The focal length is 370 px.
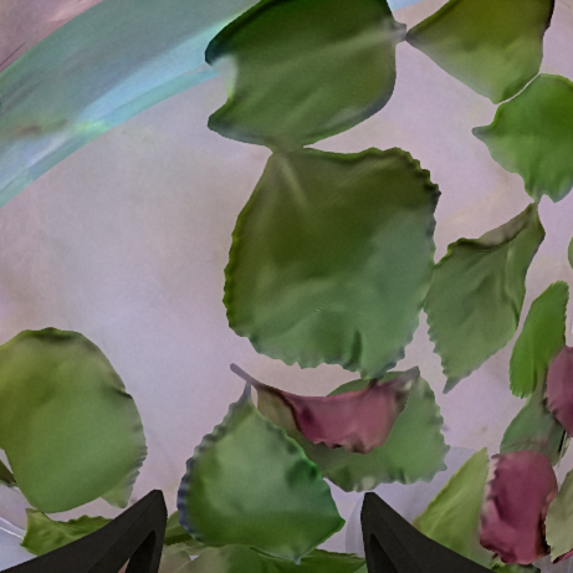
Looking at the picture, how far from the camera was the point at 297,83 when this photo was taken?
0.279 feet

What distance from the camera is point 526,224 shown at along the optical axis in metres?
0.119

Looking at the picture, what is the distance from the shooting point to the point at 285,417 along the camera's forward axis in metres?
0.128

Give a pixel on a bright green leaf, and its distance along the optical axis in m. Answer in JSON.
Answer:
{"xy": [556, 151], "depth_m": 0.123}

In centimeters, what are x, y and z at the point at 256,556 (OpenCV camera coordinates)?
(-1.4, 14.2, 15.8)

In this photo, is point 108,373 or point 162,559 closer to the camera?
point 108,373

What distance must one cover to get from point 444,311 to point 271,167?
0.296 feet

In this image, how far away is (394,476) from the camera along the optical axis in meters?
0.139

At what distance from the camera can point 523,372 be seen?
0.526 feet

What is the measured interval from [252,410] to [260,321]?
34mm

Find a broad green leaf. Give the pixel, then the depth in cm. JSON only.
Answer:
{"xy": [282, 506], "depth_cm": 12.0}

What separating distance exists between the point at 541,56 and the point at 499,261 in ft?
0.281

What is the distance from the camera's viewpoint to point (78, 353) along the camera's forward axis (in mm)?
99

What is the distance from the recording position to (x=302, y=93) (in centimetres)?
8.7

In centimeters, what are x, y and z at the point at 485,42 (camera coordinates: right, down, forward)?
(6.5, -7.5, 8.7)

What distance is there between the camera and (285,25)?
68 millimetres

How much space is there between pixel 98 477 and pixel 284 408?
0.070m

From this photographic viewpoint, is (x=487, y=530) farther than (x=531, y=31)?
Yes

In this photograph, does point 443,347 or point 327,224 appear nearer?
point 327,224

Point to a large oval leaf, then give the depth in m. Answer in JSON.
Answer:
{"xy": [363, 285], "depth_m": 0.110}
